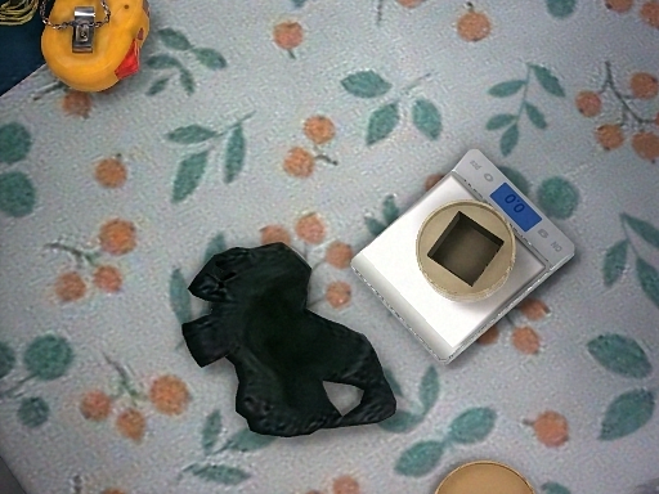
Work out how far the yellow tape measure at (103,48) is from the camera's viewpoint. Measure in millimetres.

1226 mm

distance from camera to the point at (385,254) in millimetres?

1189 mm

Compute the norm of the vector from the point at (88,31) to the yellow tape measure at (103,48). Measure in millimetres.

17 mm

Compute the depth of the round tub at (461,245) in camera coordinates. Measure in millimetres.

1180 mm

